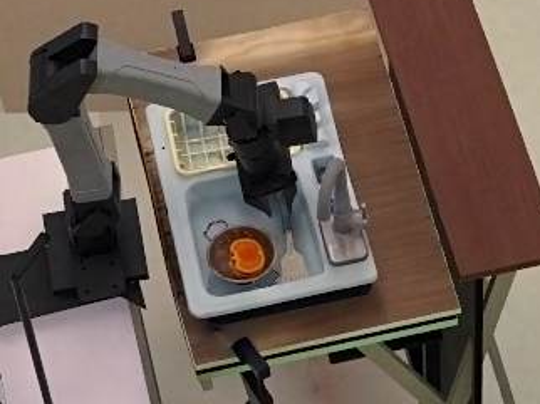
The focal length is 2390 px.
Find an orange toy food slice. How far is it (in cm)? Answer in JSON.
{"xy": [247, 258], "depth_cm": 340.7}
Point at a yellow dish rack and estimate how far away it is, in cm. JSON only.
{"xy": [227, 165], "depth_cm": 348.0}
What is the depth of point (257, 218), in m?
3.502
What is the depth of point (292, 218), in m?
3.501
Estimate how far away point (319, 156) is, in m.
3.498
